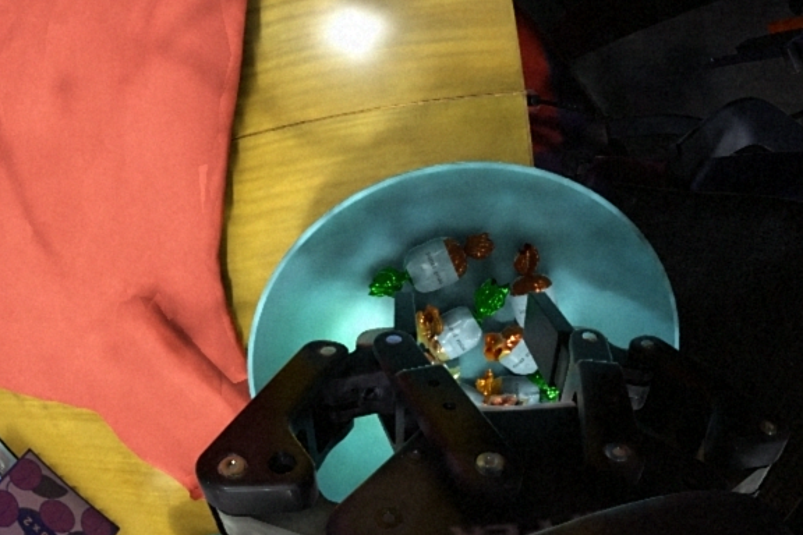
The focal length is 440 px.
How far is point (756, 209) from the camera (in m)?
0.268
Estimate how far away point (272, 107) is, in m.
0.182
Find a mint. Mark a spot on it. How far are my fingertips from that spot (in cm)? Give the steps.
Where the fingertips would meet: at (468, 311), depth: about 17.2 cm
Mint: at (439, 262), depth: about 19.3 cm
Forward = object depth - fingertip depth = 19.3 - 17.2 = 2.1 cm
Right of the fingertips: about -1.1 cm
Down from the fingertips: about -2.1 cm
Distance = sqrt(forward^2 + right^2 + down^2) = sqrt(2.1^2 + (-1.1)^2 + (-2.1)^2) = 3.2 cm
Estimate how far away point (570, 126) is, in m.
0.867
